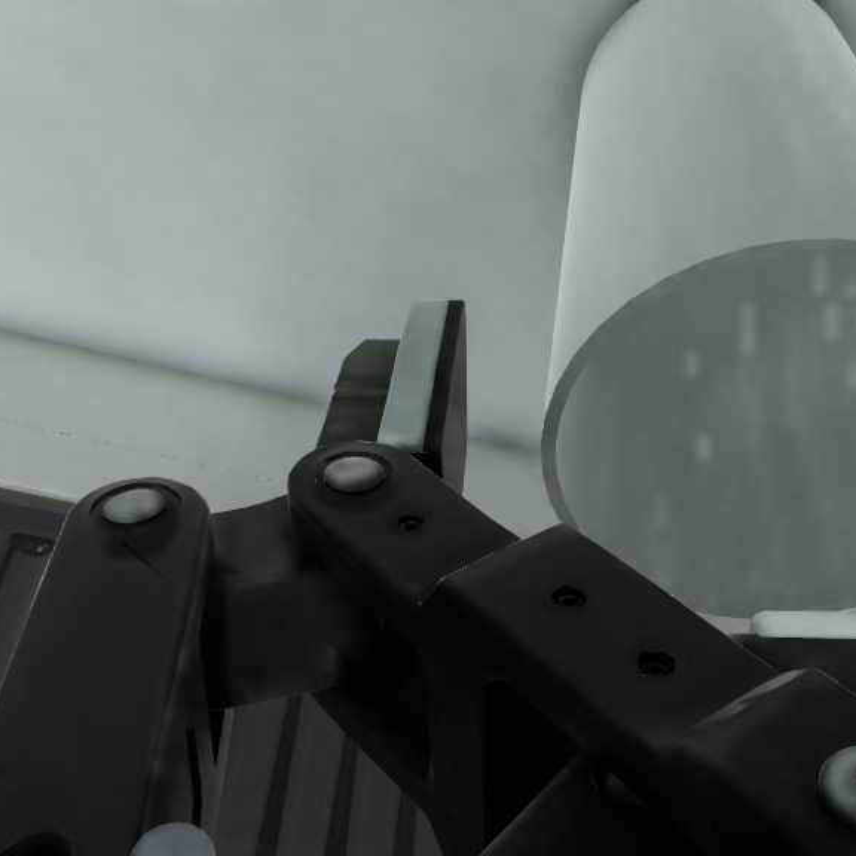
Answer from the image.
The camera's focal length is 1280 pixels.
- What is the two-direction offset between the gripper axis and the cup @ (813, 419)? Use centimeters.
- It's 1.3cm right and 3.1cm down.
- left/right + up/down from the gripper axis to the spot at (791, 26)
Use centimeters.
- It's 0.9cm right and 2.7cm up.
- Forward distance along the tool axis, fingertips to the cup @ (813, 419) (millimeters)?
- Something like 30mm.
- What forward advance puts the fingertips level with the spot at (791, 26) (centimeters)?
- I'd say 5.8cm.
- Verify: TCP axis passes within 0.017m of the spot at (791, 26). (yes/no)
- No
